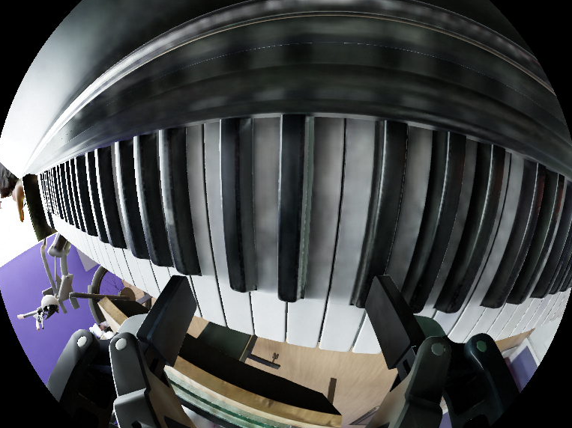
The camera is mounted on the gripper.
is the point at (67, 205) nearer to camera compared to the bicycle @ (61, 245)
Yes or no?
Yes

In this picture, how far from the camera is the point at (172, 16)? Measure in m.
0.014 m

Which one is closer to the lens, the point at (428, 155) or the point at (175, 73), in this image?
The point at (175, 73)

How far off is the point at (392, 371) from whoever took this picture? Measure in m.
1.184 m

